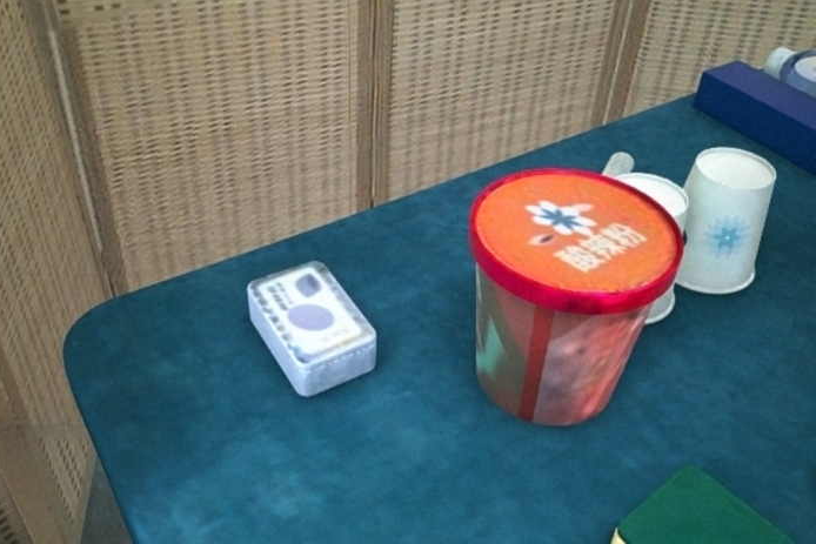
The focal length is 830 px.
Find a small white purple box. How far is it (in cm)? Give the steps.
Location: (308, 346)
Edges: (271, 351), (351, 300)
Size in pixels = √((351 − 271)² + (351 − 300)²) = 95 px
Real size ≈ 6.2 cm
Depth = focal length × real size / size in pixels = 830 × 6.2 / 95 = 54.2 cm
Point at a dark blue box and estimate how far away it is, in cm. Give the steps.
Location: (754, 98)
Edges: (750, 139), (783, 81)
Size in pixels = √((783 − 750)² + (139 − 81)²) = 67 px
Real size ≈ 6.4 cm
Depth = focal length × real size / size in pixels = 830 × 6.4 / 67 = 79.3 cm
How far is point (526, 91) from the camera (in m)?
1.53
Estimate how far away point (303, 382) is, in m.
0.52
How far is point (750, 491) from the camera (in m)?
0.48
